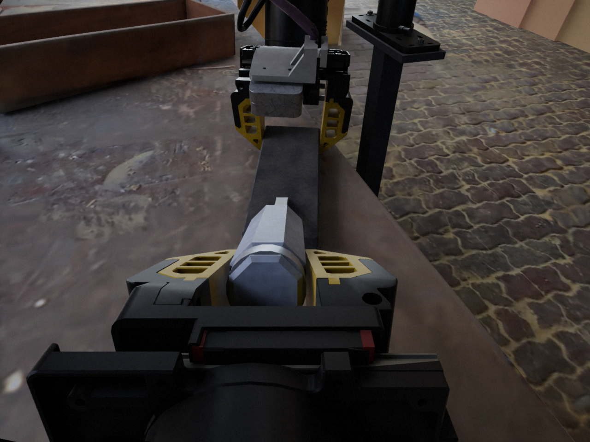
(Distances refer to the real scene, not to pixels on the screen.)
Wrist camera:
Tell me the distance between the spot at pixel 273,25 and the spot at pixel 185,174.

0.159 meters.

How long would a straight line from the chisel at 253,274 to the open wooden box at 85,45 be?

0.497 meters.

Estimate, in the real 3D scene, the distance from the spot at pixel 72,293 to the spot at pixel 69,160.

0.186 meters.

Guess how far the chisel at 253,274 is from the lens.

0.146 meters.

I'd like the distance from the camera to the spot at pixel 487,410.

0.237 meters.

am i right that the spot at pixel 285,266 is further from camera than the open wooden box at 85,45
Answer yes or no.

No.

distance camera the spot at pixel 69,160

0.424 meters.

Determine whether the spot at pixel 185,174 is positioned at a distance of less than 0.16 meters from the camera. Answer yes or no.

No.

